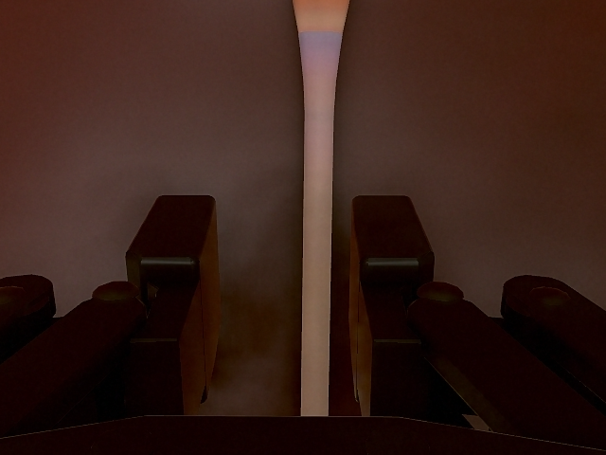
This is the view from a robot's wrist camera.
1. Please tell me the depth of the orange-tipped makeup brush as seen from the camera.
about 4.8 inches
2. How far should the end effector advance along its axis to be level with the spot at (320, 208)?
about 0.9 inches
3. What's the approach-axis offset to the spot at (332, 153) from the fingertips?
about 1.1 inches
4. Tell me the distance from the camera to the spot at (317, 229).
about 4.8 inches
